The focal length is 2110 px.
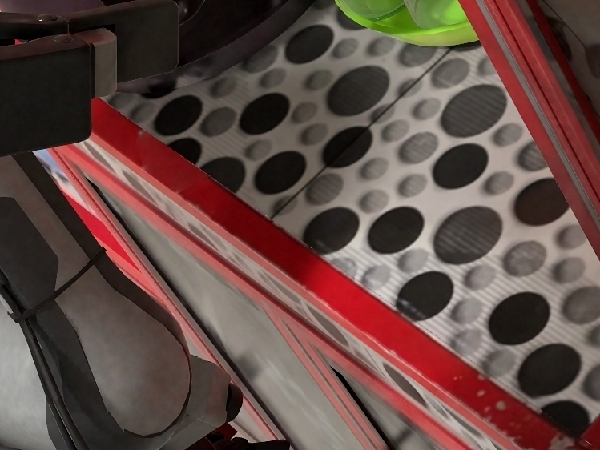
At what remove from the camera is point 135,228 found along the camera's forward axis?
1705mm

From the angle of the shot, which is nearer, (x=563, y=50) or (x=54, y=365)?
(x=563, y=50)

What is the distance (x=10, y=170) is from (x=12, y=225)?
1.17 inches

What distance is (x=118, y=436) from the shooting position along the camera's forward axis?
1.180m

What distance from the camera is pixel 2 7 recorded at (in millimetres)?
1449

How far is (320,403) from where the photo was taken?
1.625 metres

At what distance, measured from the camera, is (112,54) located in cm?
57.4

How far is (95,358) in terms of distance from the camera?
116.8cm

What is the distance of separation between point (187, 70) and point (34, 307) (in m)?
0.340

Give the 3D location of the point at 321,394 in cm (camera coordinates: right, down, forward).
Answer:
(1.6, 12.7, 158.8)

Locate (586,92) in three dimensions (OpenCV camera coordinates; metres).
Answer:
(0.125, -0.058, 0.917)

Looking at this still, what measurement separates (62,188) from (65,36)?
144.6 centimetres

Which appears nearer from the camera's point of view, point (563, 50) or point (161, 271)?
point (563, 50)

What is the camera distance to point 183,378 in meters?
1.207

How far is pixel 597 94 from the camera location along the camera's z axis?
90.9 cm

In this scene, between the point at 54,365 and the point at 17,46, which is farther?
the point at 54,365

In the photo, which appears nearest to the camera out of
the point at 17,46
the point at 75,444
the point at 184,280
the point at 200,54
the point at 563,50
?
the point at 17,46

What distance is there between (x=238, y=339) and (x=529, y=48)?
83.5cm

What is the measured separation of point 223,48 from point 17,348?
12.59 inches

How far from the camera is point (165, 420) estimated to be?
1.197 metres

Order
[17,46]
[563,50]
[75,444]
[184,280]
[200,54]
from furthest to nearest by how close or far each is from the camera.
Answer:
1. [184,280]
2. [200,54]
3. [75,444]
4. [563,50]
5. [17,46]

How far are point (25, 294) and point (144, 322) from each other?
0.077 m

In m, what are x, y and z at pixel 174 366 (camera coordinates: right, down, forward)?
(-0.071, 0.080, 1.199)
